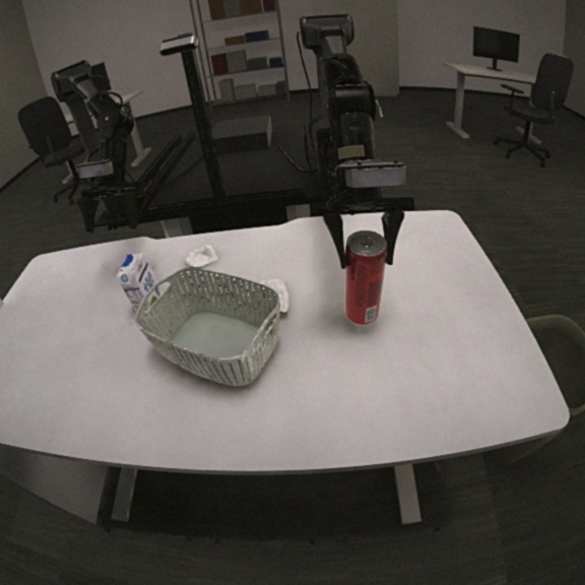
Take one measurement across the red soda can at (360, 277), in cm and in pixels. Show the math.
Real size: about 5.4 cm
Edge pixels: (345, 277), (383, 278)
Size in pixels = sqrt((383 - 345)^2 + (278 - 277)^2) = 38 px
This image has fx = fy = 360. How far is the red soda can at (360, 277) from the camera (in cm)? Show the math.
Depth = focal length * real size / size in pixels = 360 * 5.4 / 38 = 51.2 cm
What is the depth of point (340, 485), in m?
1.048
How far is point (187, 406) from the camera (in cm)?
50.5
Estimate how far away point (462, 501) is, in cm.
92.9
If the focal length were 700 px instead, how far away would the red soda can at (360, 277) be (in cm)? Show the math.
Depth = focal length * real size / size in pixels = 700 * 5.4 / 38 = 99.5 cm
